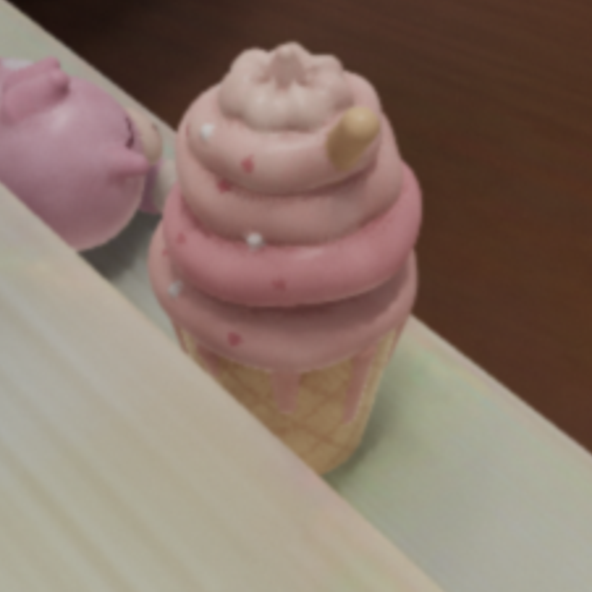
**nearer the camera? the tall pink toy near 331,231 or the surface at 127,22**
tall pink toy near 331,231

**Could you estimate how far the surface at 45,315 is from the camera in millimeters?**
125

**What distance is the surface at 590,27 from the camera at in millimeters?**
382

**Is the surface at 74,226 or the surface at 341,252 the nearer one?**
surface at 341,252

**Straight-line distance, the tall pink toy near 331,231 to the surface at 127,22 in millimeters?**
253

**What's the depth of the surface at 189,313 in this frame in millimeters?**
159

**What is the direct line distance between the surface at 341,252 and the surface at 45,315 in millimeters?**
39

